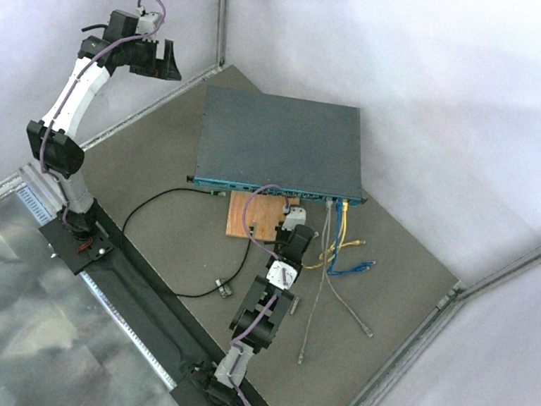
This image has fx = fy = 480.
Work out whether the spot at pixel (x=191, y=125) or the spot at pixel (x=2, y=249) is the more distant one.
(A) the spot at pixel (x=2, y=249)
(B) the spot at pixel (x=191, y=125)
(B)

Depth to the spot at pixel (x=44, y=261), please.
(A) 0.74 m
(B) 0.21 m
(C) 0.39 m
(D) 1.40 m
(D)

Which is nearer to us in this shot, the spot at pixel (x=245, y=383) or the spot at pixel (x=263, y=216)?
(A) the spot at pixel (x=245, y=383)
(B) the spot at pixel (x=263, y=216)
(A)

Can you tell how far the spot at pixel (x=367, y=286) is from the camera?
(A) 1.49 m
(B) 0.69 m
(A)

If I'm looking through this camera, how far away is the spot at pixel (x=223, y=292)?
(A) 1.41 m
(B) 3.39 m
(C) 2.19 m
(A)

